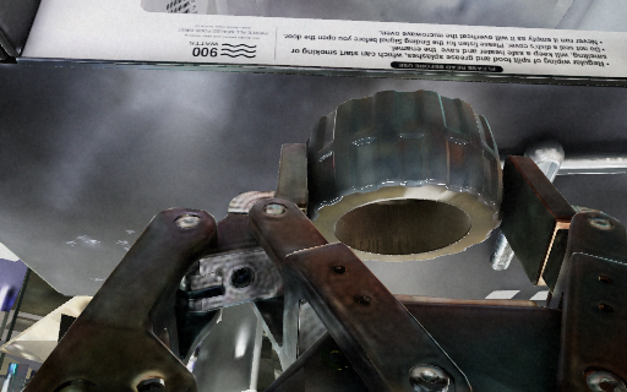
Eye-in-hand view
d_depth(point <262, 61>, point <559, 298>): 110 millimeters
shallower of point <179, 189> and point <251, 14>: point <179, 189>
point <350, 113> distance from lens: 149 millimeters
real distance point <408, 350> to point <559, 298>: 47 millimeters
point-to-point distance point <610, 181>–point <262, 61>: 200 millimeters
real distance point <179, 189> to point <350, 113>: 181 millimeters
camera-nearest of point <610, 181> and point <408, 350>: point <408, 350>
